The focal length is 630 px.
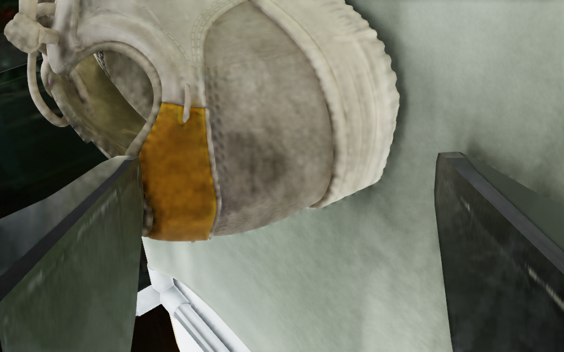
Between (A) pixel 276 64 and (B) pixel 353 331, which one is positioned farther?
(B) pixel 353 331

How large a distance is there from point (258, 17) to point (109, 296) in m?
0.08

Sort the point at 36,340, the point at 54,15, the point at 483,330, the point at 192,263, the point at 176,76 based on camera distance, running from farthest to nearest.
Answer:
the point at 192,263 → the point at 54,15 → the point at 176,76 → the point at 483,330 → the point at 36,340

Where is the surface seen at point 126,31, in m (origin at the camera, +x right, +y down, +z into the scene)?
(-0.037, -0.034, 0.148)

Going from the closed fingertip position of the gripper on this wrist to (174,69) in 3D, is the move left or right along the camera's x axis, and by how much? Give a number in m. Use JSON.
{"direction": "left", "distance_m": 0.026}

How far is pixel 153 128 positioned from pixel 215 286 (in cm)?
23.0

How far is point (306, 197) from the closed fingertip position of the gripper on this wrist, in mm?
28

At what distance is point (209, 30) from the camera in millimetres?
149

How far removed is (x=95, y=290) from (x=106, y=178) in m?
0.02

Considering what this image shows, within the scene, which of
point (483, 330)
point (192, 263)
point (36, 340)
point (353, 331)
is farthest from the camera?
point (192, 263)

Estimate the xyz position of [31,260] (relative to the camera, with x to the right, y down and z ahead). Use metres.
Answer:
(-0.031, 0.010, 0.077)

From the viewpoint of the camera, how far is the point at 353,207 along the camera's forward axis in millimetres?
207

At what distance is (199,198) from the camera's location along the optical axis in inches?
5.68

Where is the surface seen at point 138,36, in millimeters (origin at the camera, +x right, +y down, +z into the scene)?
(-33, -33, 146)

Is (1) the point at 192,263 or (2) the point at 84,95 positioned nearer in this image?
(2) the point at 84,95

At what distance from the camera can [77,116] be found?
179 millimetres

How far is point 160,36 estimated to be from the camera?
145 millimetres

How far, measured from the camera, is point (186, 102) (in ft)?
0.45

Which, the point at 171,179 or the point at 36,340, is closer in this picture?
the point at 36,340

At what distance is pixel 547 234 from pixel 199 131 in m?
0.08

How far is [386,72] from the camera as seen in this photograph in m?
0.16

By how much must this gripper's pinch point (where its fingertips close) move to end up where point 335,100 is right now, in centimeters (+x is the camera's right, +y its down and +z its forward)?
(1.0, -2.6, 1.9)

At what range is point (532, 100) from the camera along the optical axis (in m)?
0.13

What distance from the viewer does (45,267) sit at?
0.08 metres

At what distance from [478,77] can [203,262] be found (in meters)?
0.24

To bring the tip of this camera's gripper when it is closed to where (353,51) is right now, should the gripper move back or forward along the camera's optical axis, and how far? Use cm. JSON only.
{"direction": "forward", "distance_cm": 2.3}
